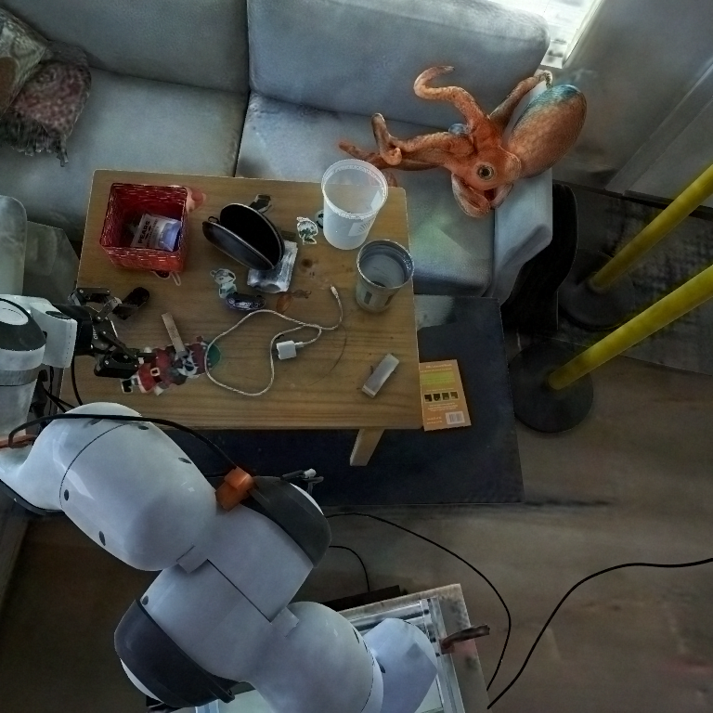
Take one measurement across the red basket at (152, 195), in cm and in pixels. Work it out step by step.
Physical size ~ 14.7 cm
Edge pixels: (141, 270), (147, 185)
Apparent size = sqrt((147 - 141)**2 + (270 - 185)**2) = 85 px
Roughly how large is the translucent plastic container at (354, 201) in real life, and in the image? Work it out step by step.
Physical size ~ 16.2 cm
Edge pixels: (353, 159), (357, 247)
Apparent size = sqrt((357 - 353)**2 + (247 - 159)**2) = 88 px
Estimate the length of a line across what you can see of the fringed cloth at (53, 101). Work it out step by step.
Physical size ~ 18.8 cm
Edge pixels: (19, 91), (82, 110)
Apparent size = sqrt((82 - 19)**2 + (110 - 91)**2) = 66 px
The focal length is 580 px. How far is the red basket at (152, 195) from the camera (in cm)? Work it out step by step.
Distance from the camera = focal length * physical size / apparent size = 580 * 14.7 / 85 = 100.3 cm
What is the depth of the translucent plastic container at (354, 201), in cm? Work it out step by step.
Distance from the camera = focal length * physical size / apparent size = 580 * 16.2 / 88 = 106.8 cm
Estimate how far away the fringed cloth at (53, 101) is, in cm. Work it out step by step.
Distance from the camera = focal length * physical size / apparent size = 580 * 18.8 / 66 = 165.2 cm
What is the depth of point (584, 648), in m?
1.82
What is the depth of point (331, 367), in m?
1.03
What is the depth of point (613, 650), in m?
1.83
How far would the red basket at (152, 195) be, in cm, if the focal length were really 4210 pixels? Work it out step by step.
Distance from the camera = focal length * physical size / apparent size = 4210 * 14.7 / 85 = 728.1 cm
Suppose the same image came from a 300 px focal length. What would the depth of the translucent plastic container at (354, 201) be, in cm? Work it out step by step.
Distance from the camera = focal length * physical size / apparent size = 300 * 16.2 / 88 = 55.2 cm
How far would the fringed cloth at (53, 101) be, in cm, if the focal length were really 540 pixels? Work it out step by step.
Distance from the camera = focal length * physical size / apparent size = 540 * 18.8 / 66 = 153.8 cm
